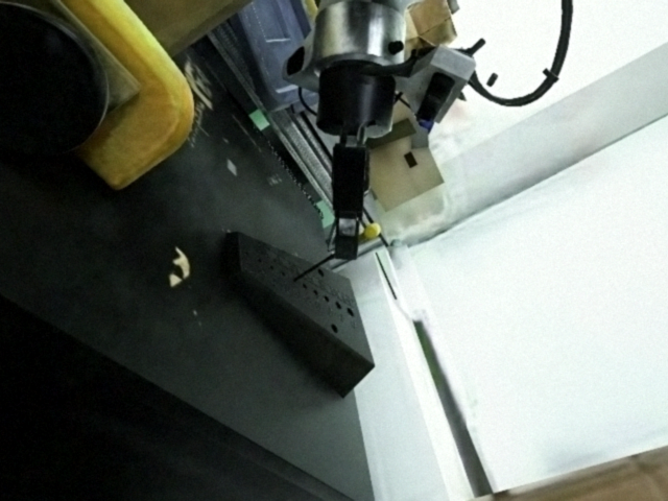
Which one is deeper in the image, the surface at (195, 268) or the surface at (29, 414)?
the surface at (195, 268)
Looking at this photo, is the surface at (254, 257) farther from the camera than the surface at (82, 377)? Reply YES or NO.
YES
How much more remote from the camera is the surface at (430, 114) than the surface at (271, 498) in inches?
about 2.7 inches
